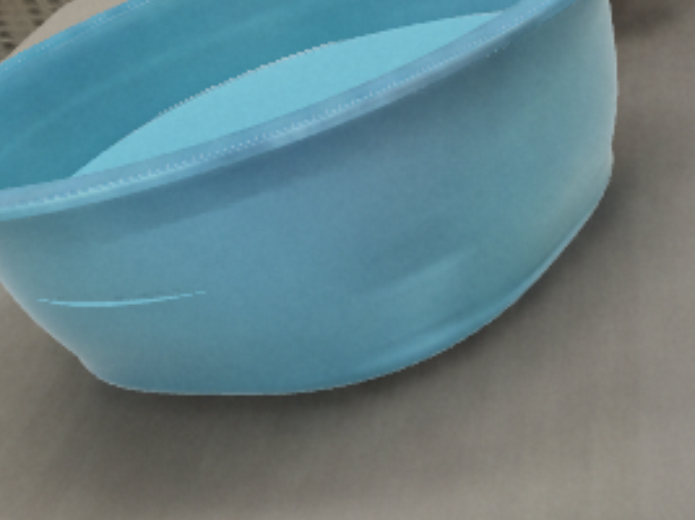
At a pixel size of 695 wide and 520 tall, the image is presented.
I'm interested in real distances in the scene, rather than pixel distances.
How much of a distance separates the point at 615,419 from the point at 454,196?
0.243ft

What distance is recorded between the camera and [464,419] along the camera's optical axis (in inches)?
16.13

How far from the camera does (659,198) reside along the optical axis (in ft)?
1.614

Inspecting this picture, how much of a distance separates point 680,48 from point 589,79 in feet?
0.558

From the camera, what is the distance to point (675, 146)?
0.525 m

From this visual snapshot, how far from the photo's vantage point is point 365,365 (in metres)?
0.438

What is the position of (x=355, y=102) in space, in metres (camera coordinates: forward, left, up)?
(0.377, -0.002, 0.039)

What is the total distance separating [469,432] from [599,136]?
11.8cm

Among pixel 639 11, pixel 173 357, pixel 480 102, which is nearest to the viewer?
pixel 480 102

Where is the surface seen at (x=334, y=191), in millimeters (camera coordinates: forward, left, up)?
(402, 3, 18)

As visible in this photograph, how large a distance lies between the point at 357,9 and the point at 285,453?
0.230 m

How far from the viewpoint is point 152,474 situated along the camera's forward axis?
0.441m

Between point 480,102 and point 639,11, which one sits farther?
point 639,11

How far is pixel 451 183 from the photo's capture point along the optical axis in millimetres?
414

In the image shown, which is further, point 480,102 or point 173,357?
point 173,357

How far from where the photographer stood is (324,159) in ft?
1.302

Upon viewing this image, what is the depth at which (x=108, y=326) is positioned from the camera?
45.1 centimetres
